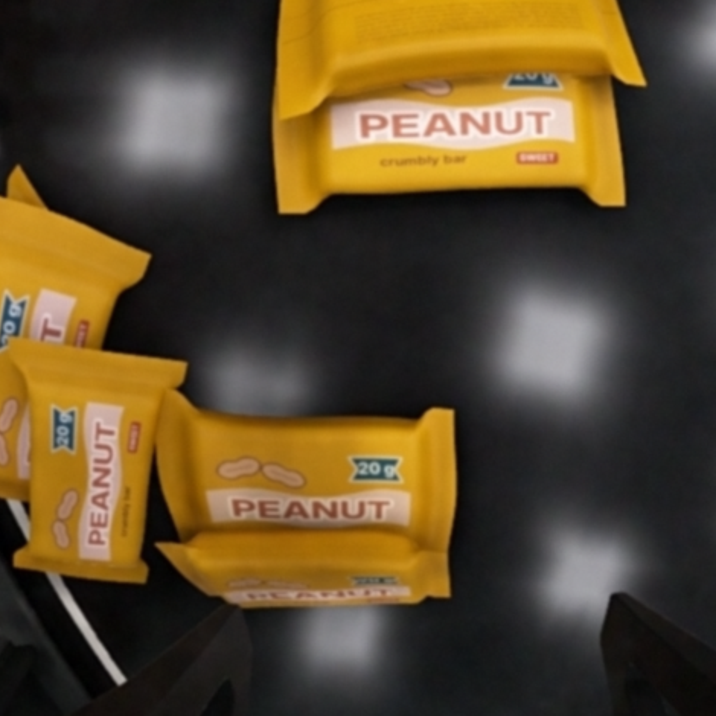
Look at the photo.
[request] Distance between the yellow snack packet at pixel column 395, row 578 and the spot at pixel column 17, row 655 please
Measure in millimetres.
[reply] 139mm.
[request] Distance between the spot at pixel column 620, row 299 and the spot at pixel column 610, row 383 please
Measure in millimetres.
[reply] 22mm.
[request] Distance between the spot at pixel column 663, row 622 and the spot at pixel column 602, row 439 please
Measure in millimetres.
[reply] 64mm.
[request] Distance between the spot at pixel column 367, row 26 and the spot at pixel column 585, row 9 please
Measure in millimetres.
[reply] 43mm.
